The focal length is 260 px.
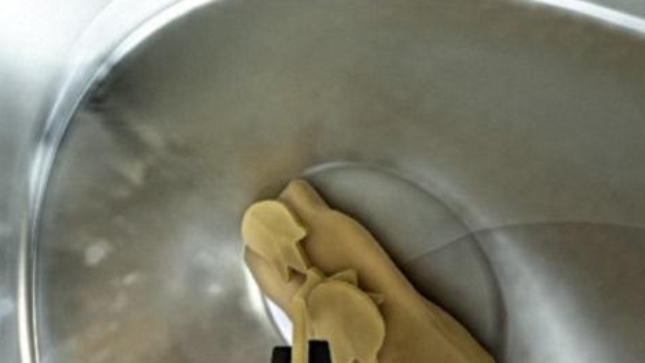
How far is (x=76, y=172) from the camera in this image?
0.10 m

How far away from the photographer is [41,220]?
10.0 cm

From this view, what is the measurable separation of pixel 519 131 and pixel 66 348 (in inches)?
7.88

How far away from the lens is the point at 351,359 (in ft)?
0.42

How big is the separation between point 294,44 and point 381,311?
0.12 meters

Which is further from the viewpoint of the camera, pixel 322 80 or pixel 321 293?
pixel 321 293

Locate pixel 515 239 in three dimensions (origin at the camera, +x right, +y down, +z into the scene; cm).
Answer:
(7.4, 2.2, 11.3)

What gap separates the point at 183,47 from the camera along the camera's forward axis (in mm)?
68

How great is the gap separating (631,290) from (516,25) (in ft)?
0.29

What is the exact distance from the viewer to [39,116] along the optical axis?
0.08 m

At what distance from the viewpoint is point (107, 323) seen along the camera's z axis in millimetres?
135

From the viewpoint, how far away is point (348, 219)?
139 millimetres

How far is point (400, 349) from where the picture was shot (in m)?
0.13

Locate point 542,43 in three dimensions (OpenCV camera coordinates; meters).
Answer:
(0.029, -0.019, 0.036)

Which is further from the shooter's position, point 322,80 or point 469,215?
point 469,215

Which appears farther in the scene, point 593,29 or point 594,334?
point 594,334

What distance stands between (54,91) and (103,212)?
0.07 meters
